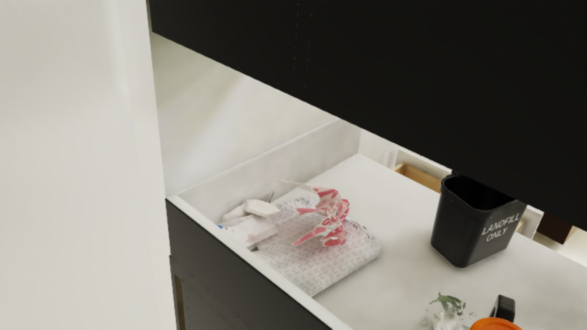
Input: For this image, determine the depth of the white tissue at column 440, row 324.
Output: The distance from the camera to the white tissue at column 440, row 324 comes out to 830mm.
Input: For this image, determine the depth of the plastic bag at column 327, row 218.
Output: The distance from the camera to the plastic bag at column 327, row 218 comes out to 931mm.
Input: For this image, determine the depth of point column 235, row 132.
Output: The distance from the camera to point column 235, row 132 comes out to 957mm.
Input: For this image, determine the depth of point column 192, row 263.
Output: The distance from the camera to point column 192, row 263 comes out to 906mm.
